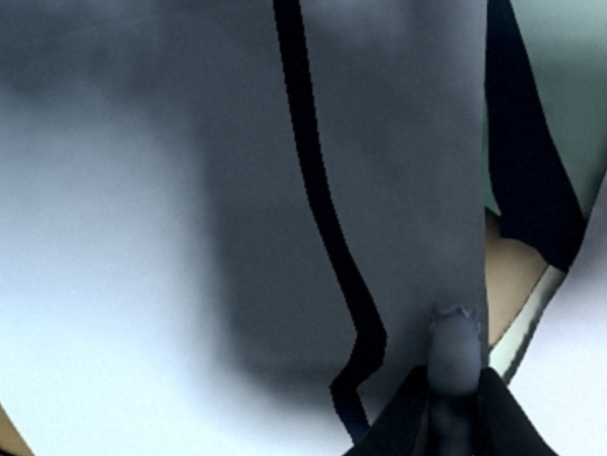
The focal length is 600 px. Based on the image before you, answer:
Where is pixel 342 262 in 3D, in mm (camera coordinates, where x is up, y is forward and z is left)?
(-6, 103, -7)

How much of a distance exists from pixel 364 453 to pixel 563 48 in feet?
0.300

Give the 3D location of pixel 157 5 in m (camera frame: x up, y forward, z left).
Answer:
(0.036, 0.092, 0.025)

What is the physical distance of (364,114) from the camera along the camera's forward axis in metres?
0.090

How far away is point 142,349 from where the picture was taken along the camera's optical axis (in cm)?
12.9

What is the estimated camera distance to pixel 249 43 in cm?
9.0

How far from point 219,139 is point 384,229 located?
0.031 meters

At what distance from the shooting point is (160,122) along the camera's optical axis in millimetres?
101

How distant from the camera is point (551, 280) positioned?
0.473 ft

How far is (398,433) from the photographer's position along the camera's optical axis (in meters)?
0.079

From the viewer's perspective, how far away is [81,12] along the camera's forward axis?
9.7 cm

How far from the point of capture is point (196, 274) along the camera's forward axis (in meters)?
0.114

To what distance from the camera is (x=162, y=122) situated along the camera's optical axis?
0.331 feet

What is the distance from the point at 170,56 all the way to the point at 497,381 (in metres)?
0.077

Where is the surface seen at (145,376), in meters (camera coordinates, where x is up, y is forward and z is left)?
(-0.034, 0.133, 0.037)
